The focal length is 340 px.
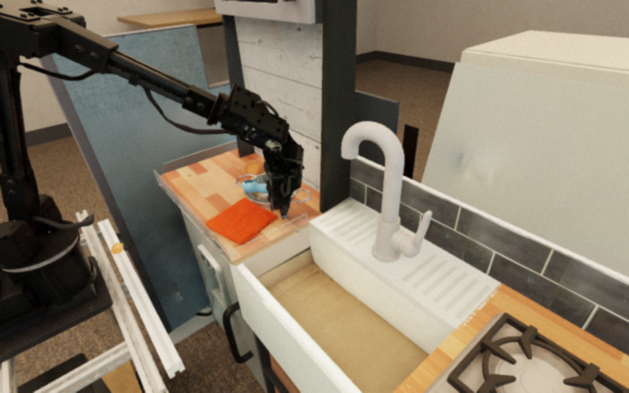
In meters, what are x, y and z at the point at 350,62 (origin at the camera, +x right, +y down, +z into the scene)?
(0.061, -0.225, 0.576)

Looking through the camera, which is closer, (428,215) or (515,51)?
(428,215)

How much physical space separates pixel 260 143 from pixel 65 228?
11.45 inches

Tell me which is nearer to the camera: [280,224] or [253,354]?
[280,224]

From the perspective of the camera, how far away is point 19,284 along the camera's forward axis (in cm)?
45.5

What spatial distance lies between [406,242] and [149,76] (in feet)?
1.325

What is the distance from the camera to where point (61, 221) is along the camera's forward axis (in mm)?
504

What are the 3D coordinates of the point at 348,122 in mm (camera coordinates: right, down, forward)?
(63, -137, 631)

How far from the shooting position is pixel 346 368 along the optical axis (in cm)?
51.4

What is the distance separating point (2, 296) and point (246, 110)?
1.291 feet

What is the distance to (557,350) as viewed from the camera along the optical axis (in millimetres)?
397

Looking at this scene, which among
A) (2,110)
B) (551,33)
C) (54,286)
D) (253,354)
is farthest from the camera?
(551,33)

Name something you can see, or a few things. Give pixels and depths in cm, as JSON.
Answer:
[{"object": "scoop", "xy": [262, 187], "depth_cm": 59.6}, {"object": "tap spout", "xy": [392, 146], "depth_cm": 46.6}, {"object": "orange cloth", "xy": [246, 225], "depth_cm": 64.8}, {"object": "tap lever", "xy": [409, 250], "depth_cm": 51.4}]

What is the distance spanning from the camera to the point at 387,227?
53.1cm

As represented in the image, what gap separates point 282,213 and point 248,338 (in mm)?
424

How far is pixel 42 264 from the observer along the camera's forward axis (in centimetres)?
44.4

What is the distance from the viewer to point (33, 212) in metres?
0.446

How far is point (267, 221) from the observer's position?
0.656 meters
